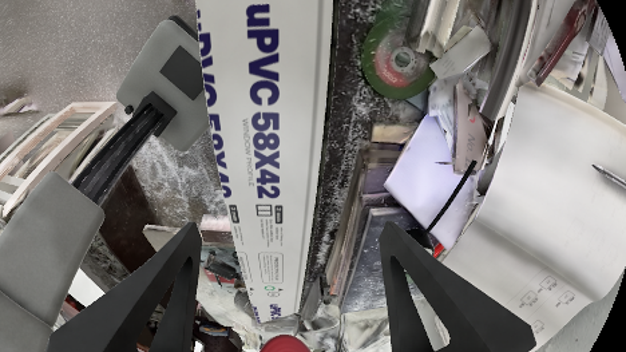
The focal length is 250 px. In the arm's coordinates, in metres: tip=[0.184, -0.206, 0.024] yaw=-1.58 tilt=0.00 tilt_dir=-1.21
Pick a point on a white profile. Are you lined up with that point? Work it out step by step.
White profile: pixel (285, 114)
Going straight down, the gripper lands at: (290, 176)
Offset right in the image: about -0.002 m
Offset up in the image: about 0.037 m
Image right, in the arm's axes = (cos(yaw), sin(yaw)) = (cos(-1.58), sin(-1.58)) = (-0.009, -1.000)
Image up, in the arm's axes = (-sin(yaw), cos(yaw)) = (1.000, -0.009)
Move = offset right * image right + offset up * image up = -0.002 * (-0.009, -1.000) + 0.037 * (1.000, -0.009) = (0.037, 0.002) m
New position = tip + move = (0.184, -0.206) + (0.037, 0.002) = (0.221, -0.204) m
Distance to move = sqrt(0.037^2 + 0.002^2) = 0.037 m
Lined up (within 0.02 m)? 0.037 >= 0.02, so no
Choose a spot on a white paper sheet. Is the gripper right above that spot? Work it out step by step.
White paper sheet: pixel (413, 181)
Going straight down, the gripper lands at: (290, 176)
Offset right in the image: about 0.132 m
Offset up in the image: about -0.065 m
Image right, in the arm's axes = (cos(yaw), sin(yaw)) = (cos(-1.58), sin(-1.58)) = (-0.009, -1.000)
Image up, in the arm's axes = (-sin(yaw), cos(yaw)) = (1.000, -0.009)
Move = offset right * image right + offset up * image up = 0.132 * (-0.009, -1.000) + (-0.065) * (1.000, -0.009) = (-0.066, -0.131) m
New position = tip + move = (0.184, -0.206) + (-0.066, -0.131) = (0.118, -0.337) m
Distance to move = sqrt((-0.066)^2 + (-0.131)^2) = 0.147 m
Lined up (within 0.02 m)? 0.147 >= 0.02, so no
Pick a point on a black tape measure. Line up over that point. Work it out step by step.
Black tape measure: pixel (419, 233)
Going straight down, the gripper lands at: (290, 176)
Offset right in the image: about 0.152 m
Offset up in the image: about -0.124 m
Image right, in the arm's axes = (cos(yaw), sin(yaw)) = (cos(-1.58), sin(-1.58)) = (-0.009, -1.000)
Image up, in the arm's axes = (-sin(yaw), cos(yaw)) = (1.000, -0.009)
Move = offset right * image right + offset up * image up = 0.152 * (-0.009, -1.000) + (-0.124) * (1.000, -0.009) = (-0.125, -0.151) m
New position = tip + move = (0.184, -0.206) + (-0.125, -0.151) = (0.059, -0.357) m
Distance to move = sqrt((-0.125)^2 + (-0.151)^2) = 0.196 m
Lined up to begin with (within 0.02 m)? 0.196 >= 0.02, so no
